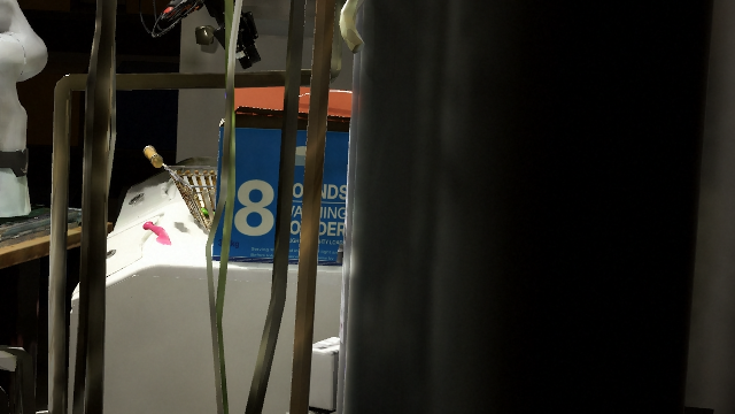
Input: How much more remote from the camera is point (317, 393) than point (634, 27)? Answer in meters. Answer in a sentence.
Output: Depth difference is 1.00m.
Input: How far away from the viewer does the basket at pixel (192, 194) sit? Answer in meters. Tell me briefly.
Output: About 4.37m from the camera.
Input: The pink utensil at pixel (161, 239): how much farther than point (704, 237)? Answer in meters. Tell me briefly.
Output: Something like 0.79m.
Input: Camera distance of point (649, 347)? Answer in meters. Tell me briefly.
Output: About 2.99m.
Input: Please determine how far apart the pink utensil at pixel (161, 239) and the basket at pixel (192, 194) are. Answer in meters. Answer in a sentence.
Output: The distance is about 0.11m.
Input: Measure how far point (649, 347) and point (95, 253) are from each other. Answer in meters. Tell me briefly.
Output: Estimated: 0.73m.
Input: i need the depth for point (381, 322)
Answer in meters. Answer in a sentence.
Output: Its depth is about 3.02m.
